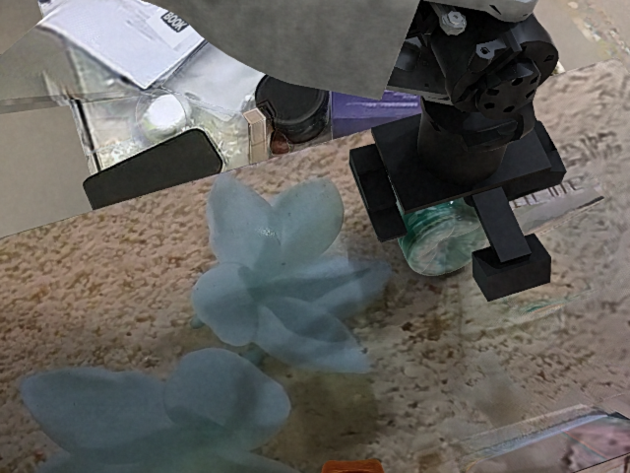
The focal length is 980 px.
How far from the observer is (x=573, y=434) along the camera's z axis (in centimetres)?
67.8

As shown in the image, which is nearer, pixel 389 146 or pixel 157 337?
pixel 389 146

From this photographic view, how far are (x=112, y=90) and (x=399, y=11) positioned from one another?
2.622ft

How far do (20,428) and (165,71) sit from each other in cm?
63.6

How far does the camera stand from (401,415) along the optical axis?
0.693 metres

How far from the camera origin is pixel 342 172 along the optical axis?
2.679 ft

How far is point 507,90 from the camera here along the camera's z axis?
512mm

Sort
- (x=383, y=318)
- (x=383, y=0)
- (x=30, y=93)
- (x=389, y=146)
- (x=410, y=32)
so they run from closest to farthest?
(x=383, y=0) < (x=410, y=32) < (x=389, y=146) < (x=383, y=318) < (x=30, y=93)

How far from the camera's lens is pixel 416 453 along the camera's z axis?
0.677 meters

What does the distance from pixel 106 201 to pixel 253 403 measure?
0.532 metres

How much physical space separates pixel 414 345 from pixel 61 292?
0.280 meters

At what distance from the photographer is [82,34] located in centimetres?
128.3

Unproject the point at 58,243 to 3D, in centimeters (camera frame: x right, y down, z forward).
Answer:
(-20.9, 0.6, 79.5)

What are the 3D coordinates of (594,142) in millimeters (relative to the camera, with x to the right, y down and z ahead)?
(234, -79, 818)

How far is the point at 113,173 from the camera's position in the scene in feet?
3.915

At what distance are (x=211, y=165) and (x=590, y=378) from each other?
0.617 m

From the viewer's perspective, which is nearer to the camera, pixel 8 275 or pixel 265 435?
pixel 265 435

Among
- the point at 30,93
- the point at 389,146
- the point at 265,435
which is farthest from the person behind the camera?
the point at 30,93

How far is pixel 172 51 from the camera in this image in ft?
4.119

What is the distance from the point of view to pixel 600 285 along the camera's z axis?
74.2 centimetres

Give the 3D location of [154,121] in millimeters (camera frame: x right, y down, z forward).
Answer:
(-201, -144, 1222)

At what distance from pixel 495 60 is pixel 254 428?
32.7cm

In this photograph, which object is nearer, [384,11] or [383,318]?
[384,11]
